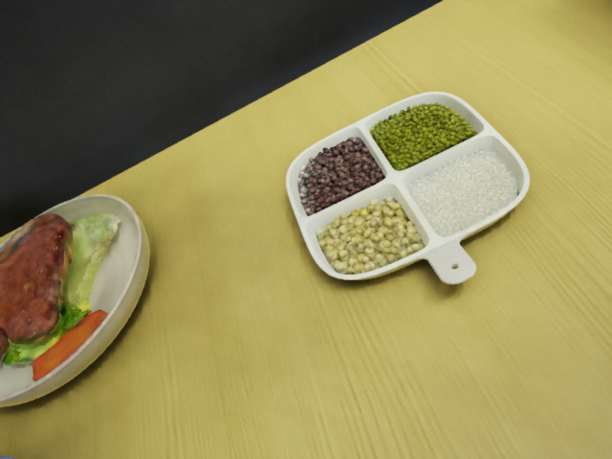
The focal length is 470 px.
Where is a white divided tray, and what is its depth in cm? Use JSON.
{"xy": [435, 249], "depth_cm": 30.7}
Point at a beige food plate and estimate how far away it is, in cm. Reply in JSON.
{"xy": [121, 297], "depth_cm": 36.5}
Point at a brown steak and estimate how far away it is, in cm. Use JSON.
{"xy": [47, 235], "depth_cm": 45.0}
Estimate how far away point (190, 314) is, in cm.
37.6
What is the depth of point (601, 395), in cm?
24.2
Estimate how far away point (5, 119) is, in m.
0.522
